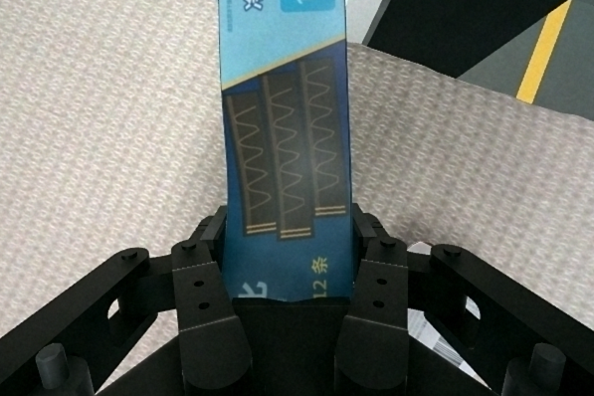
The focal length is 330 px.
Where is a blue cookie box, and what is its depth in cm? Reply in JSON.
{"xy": [294, 250], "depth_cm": 12.1}
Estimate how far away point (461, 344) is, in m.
0.093
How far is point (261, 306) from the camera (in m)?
0.082
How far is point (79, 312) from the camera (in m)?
0.081
